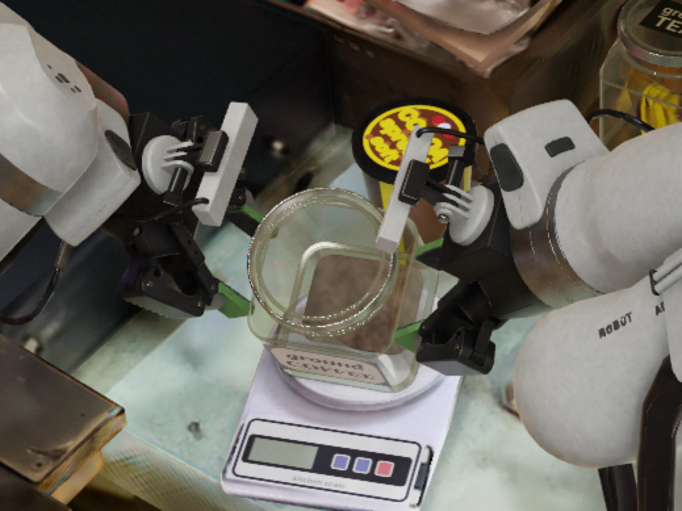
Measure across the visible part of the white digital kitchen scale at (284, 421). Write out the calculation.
Actual size ~ 15.1 cm
Opposite edges: (240, 416), (441, 448)
Apparent size = sqrt((441 - 240)**2 + (448 - 416)**2) = 204 px
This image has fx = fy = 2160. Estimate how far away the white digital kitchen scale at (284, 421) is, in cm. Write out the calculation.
Distance from the camera = focal length * actual size / apparent size = 2160 * 15.1 / 204 = 159.9 cm
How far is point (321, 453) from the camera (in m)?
1.55
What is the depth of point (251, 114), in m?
1.40
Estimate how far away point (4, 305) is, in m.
1.57
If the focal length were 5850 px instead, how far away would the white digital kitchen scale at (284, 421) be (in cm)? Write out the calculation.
Distance from the camera = focal length * actual size / apparent size = 5850 * 15.1 / 204 = 433.0 cm
